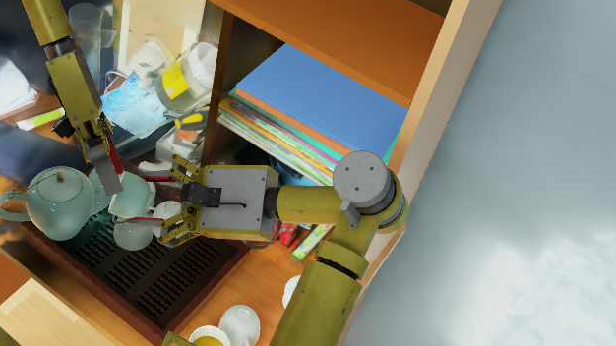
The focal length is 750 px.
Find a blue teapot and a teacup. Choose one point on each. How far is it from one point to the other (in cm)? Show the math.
Blue teapot: pixel (78, 208), depth: about 116.7 cm
Teacup: pixel (138, 188), depth: about 104.4 cm
Difference in the image plane: about 11.5 cm
Depth difference = 116.7 - 104.4 = 12.3 cm
Straight-line distance = sqrt(difference in the image plane^2 + depth difference^2) = sqrt(11.5^2 + 12.3^2) = 16.8 cm
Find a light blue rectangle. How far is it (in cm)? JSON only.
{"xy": [146, 118], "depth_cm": 142.5}
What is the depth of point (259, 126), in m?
1.171
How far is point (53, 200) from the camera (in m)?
1.159
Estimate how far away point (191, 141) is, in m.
1.412
